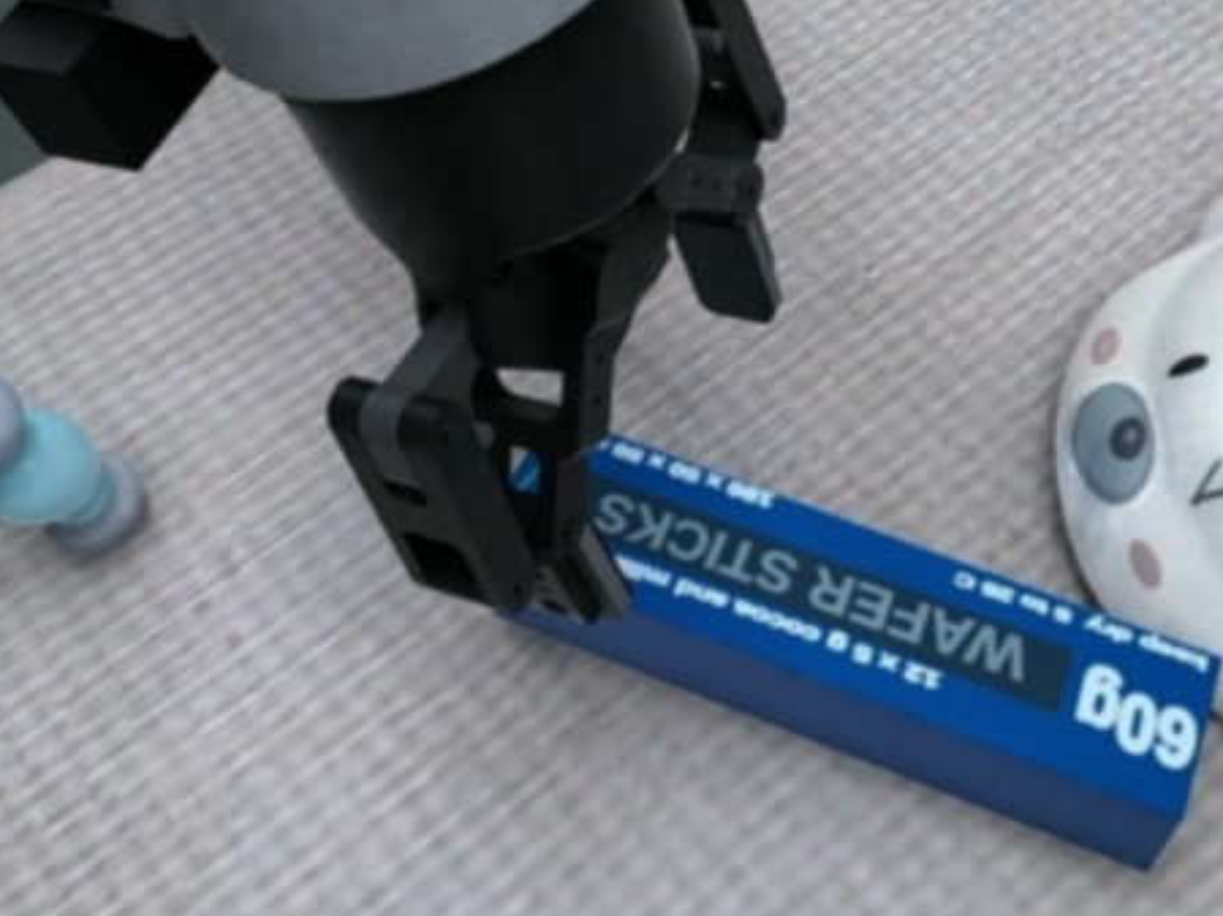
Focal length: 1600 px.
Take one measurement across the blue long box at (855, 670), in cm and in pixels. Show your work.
Physical size ≈ 6.7 cm
Endpoints: (826, 747), (907, 541)
Size in pixels = √((907 − 826)² + (747 − 541)²) = 221 px
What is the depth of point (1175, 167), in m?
0.58
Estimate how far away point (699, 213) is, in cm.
39.6
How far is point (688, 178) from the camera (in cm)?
34.8
